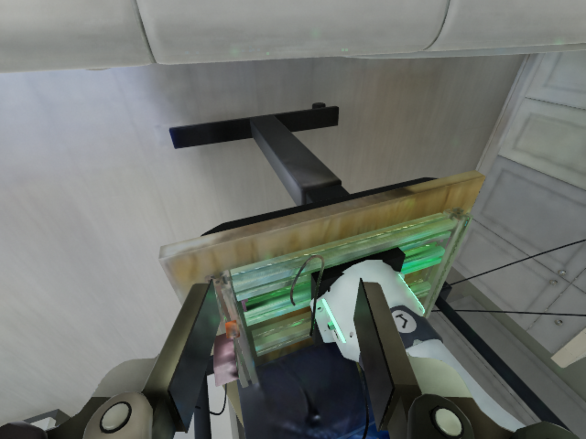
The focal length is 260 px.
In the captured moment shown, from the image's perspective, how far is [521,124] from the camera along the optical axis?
1371 mm

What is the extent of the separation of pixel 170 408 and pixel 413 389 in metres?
0.06

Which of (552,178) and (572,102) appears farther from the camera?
(552,178)

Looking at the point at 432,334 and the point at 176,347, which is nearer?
the point at 176,347

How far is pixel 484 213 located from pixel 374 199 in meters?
1.62

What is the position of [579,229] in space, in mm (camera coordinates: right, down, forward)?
(1349, 45, 1236)

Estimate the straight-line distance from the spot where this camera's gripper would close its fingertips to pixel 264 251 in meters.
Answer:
0.33

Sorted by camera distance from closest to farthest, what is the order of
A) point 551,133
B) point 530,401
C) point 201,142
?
point 530,401, point 201,142, point 551,133

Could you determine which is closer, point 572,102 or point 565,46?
point 565,46

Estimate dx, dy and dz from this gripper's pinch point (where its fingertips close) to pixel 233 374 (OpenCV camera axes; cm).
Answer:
(-7.5, 17.4, 24.1)

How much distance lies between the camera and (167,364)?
6.6 cm

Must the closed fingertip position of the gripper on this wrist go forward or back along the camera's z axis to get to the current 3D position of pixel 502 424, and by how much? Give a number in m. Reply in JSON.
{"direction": "forward", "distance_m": 0.168}

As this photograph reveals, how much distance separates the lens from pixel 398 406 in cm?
6.3

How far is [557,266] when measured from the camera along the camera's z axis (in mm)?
1351

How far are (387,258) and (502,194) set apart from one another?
1.53m

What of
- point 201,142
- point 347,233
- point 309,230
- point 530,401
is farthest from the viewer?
point 201,142

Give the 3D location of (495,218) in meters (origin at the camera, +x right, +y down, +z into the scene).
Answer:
(1.239, -0.008, 1.602)

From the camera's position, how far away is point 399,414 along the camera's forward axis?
0.06 m

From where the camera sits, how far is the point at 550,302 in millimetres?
1417

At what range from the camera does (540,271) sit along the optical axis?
1429mm

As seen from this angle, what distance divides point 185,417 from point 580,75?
1777 millimetres

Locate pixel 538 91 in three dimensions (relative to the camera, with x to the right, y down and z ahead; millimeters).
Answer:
(1193, -620, 1273)

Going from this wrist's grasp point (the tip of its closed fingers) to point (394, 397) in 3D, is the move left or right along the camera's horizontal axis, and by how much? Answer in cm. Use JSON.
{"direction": "right", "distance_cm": 2.7}

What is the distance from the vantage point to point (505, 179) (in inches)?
59.07

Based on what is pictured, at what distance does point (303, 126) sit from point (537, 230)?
54.54 inches

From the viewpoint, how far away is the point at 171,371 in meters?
0.07

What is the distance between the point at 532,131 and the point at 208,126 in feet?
5.16
